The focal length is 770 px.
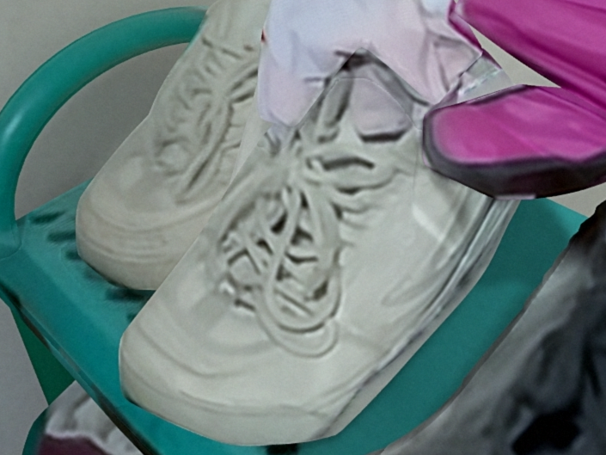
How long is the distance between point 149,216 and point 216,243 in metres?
0.09

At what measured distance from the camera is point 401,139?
0.32 metres

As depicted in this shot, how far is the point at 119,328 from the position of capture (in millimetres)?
416

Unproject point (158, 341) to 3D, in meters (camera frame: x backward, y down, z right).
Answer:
(-0.322, 0.046, -0.058)

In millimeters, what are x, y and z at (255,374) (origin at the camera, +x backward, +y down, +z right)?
(-303, 57, -18)

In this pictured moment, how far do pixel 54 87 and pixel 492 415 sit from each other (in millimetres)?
311

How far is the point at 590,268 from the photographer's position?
0.26 metres

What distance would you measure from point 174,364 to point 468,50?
7.29 inches

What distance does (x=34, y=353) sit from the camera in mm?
509

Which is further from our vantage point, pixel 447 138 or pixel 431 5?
pixel 431 5

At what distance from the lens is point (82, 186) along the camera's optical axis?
506mm

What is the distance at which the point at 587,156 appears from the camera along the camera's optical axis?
0.951 ft

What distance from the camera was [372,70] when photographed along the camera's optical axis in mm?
334

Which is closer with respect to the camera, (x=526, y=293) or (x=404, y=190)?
(x=404, y=190)

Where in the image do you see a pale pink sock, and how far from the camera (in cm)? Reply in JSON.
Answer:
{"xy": [434, 45], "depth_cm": 33.4}

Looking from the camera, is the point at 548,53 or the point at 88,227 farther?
the point at 88,227

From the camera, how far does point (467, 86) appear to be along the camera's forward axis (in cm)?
38.6

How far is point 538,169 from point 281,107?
0.11 meters
